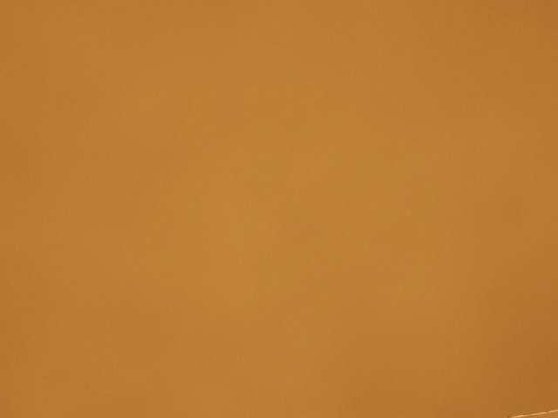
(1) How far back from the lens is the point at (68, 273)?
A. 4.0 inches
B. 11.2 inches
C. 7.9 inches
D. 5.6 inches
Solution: A. 4.0 inches
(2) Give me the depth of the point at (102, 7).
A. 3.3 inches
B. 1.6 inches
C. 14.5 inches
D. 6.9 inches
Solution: A. 3.3 inches
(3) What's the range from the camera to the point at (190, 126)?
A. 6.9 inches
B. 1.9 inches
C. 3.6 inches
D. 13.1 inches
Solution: C. 3.6 inches
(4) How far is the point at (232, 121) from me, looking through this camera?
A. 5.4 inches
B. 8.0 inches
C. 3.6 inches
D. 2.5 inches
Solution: C. 3.6 inches
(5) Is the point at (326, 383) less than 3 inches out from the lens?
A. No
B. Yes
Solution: A. No
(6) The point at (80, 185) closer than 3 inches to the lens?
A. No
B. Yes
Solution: A. No
